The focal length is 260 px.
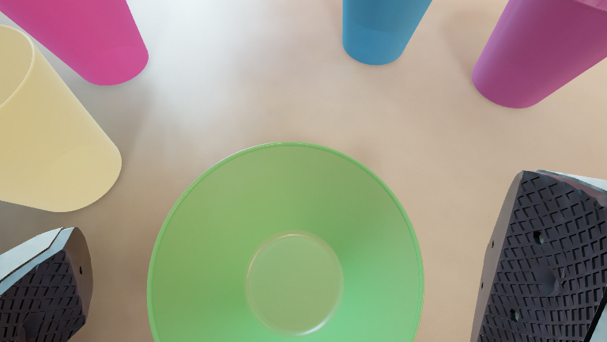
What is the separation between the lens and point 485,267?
7.1 centimetres

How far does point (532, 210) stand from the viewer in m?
0.05

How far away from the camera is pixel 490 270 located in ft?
0.21

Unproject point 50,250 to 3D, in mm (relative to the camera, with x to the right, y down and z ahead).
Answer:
(-54, 17, 56)

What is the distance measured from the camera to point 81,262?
66mm

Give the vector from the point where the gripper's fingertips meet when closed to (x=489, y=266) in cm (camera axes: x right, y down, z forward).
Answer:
(5.2, 0.5, -1.8)

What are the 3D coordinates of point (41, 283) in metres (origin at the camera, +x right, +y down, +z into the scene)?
(-0.053, 0.023, 0.052)

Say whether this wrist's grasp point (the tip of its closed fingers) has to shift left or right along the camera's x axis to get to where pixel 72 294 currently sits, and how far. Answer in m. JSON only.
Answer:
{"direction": "left", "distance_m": 0.048}

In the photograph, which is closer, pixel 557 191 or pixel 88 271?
pixel 557 191

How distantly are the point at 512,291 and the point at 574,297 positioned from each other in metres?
0.02

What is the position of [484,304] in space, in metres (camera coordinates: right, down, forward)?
(0.045, 0.033, 0.064)

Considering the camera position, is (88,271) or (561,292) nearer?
(561,292)

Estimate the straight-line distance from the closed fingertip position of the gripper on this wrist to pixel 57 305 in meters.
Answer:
0.06

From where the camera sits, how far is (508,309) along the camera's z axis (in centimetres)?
5.5

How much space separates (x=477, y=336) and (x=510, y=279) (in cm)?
2.1

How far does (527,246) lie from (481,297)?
0.03 m

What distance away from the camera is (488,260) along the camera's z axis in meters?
0.07

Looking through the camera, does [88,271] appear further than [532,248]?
Yes

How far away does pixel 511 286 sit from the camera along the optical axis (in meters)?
0.05

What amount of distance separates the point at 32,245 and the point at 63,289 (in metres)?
0.01

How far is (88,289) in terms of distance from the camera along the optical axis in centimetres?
6.8

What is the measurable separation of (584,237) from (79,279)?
0.331ft

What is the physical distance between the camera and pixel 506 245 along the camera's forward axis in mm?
55
